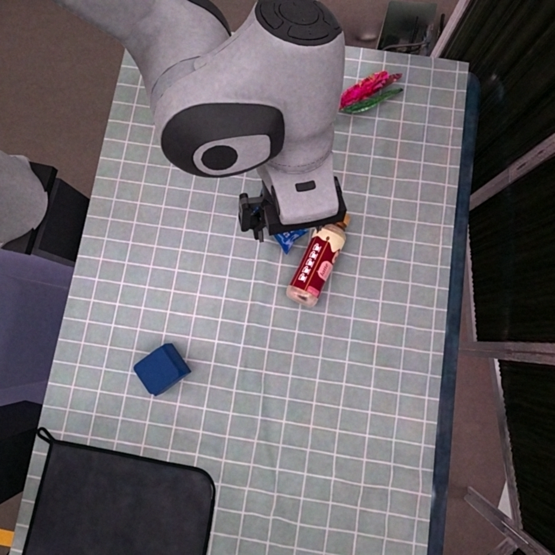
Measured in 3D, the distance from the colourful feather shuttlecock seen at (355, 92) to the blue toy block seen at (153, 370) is 23.7 inches.
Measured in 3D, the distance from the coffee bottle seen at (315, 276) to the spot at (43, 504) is 23.3 inches.
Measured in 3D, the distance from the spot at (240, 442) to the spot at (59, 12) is 75.3 inches.
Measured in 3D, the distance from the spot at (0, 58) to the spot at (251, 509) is 77.0 inches.
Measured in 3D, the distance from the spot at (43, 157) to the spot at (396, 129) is 56.0 inches.
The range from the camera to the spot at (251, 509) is 25.4 inches.
